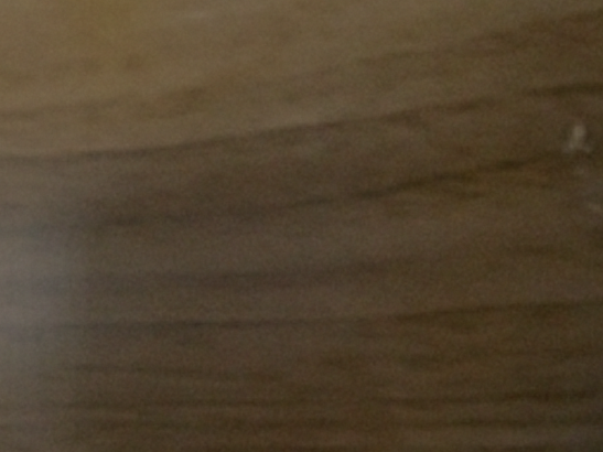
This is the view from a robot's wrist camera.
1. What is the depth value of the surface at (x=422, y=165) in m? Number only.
0.138
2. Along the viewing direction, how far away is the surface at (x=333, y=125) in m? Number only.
0.137
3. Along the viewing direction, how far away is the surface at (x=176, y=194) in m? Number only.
0.137
